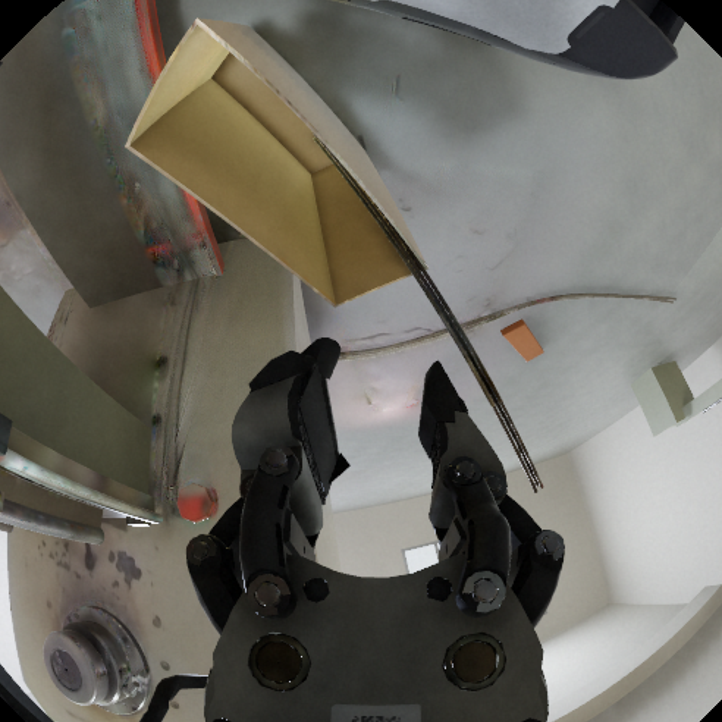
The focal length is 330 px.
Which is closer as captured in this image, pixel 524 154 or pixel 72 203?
pixel 72 203

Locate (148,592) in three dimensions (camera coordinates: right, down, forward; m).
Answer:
(-0.316, 0.335, 0.333)

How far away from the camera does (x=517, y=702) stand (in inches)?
1.33

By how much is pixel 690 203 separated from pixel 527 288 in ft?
3.10

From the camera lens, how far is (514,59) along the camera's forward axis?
47.2 centimetres

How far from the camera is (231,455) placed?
461 mm

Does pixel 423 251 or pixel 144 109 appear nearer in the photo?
pixel 144 109

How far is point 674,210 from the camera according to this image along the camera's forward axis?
0.85 m

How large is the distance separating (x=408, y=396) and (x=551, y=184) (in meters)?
1.31

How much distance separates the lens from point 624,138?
622 mm

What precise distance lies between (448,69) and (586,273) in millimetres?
1041

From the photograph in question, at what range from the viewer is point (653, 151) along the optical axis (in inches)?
25.26

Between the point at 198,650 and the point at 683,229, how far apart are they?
212.4 centimetres

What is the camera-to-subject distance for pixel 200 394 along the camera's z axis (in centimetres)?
51.6

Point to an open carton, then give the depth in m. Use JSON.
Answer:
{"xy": [263, 187], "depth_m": 0.423}

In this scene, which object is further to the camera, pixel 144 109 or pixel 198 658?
pixel 198 658

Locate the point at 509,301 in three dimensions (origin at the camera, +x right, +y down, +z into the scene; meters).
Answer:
(0.606, -0.248, 1.248)

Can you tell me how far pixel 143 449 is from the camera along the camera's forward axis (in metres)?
0.44
